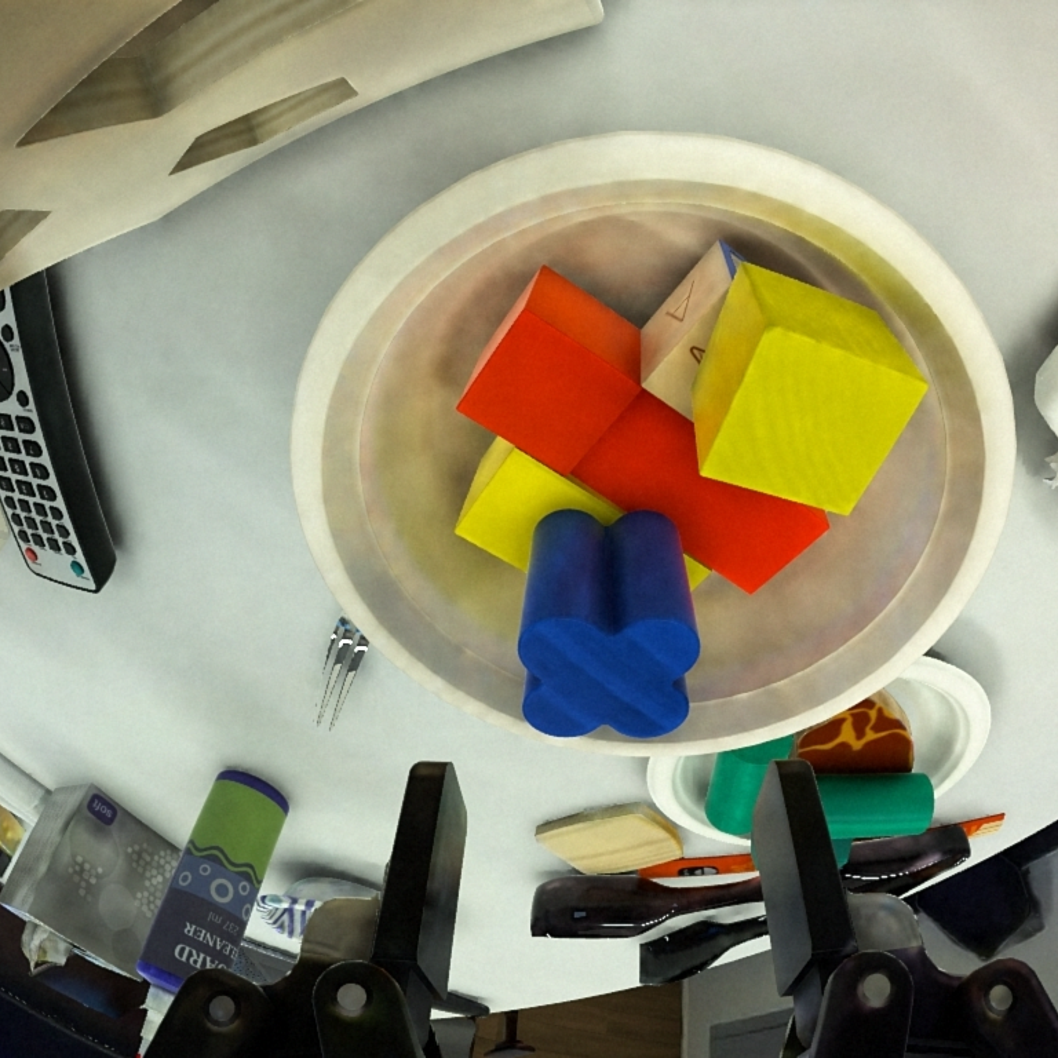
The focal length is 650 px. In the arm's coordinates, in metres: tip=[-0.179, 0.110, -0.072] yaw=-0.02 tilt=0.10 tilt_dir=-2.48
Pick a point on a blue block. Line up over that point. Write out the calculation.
Blue block: at (631, 594)
Spot straight below the gripper: (614, 683)
Offset right in the image ≈ 0.003 m
Offset up in the image ≈ 0.016 m
Image right, in the arm's axes = (cos(yaw), sin(yaw)) = (cos(-0.02), sin(-0.02)) = (1.000, -0.020)
Image up, in the arm's axes = (-sin(yaw), cos(yaw)) = (0.020, 1.000)
Move = offset right × image right + offset up × image up = 0.003 × (1.000, -0.020) + 0.016 × (0.020, 1.000) = (0.003, 0.016) m
New position = tip + move = (-0.179, 0.110) + (0.003, 0.016) = (-0.176, 0.126) m
Distance to move = √(0.003² + 0.016²) = 0.016 m
Already lined up (within 0.02 m)? 0.016 < 0.02, so yes
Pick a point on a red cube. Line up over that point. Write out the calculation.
Red cube: at (561, 369)
Spot straight below the gripper: (614, 683)
Offset right in the image ≈ -0.013 m
Offset up in the image ≈ 0.051 m
Image right, in the arm's axes = (cos(yaw), sin(yaw)) = (cos(-0.02), sin(-0.02)) = (1.000, -0.020)
Image up, in the arm's axes = (-sin(yaw), cos(yaw)) = (0.020, 1.000)
Move = offset right × image right + offset up × image up = -0.013 × (1.000, -0.020) + 0.051 × (0.020, 1.000) = (-0.012, 0.051) m
New position = tip + move = (-0.179, 0.110) + (-0.012, 0.051) = (-0.191, 0.161) m
Distance to move = √((-0.012)² + 0.051²) = 0.052 m
Already lined up (within 0.02 m)? 0.052 ≥ 0.02, so no
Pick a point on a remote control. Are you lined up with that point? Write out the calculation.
Remote control: at (13, 378)
Spot straight below the gripper: (614, 683)
Offset right in the image ≈ -0.206 m
Offset up in the image ≈ 0.050 m
Image right, in the arm's axes = (cos(yaw), sin(yaw)) = (cos(-0.02), sin(-0.02)) = (1.000, -0.020)
Image up, in the arm's axes = (-sin(yaw), cos(yaw)) = (0.020, 1.000)
Move = offset right × image right + offset up × image up = -0.206 × (1.000, -0.020) + 0.050 × (0.020, 1.000) = (-0.205, 0.054) m
New position = tip + move = (-0.179, 0.110) + (-0.205, 0.054) = (-0.384, 0.164) m
Distance to move = √((-0.205)² + 0.054²) = 0.212 m
Lined up (within 0.02 m)? 0.212 ≥ 0.02, so no
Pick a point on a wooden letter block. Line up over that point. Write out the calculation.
Wooden letter block: at (693, 301)
Spot straight below the gripper: (614, 683)
Offset right in the image ≈ 0.014 m
Offset up in the image ≈ 0.063 m
Image right, in the arm's axes = (cos(yaw), sin(yaw)) = (cos(-0.02), sin(-0.02)) = (1.000, -0.020)
Image up, in the arm's axes = (-sin(yaw), cos(yaw)) = (0.020, 1.000)
Move = offset right × image right + offset up × image up = 0.014 × (1.000, -0.020) + 0.063 × (0.020, 1.000) = (0.015, 0.063) m
New position = tip + move = (-0.179, 0.110) + (0.015, 0.063) = (-0.164, 0.173) m
Distance to move = √(0.015² + 0.063²) = 0.065 m
Already lined up (within 0.02 m)? 0.065 ≥ 0.02, so no
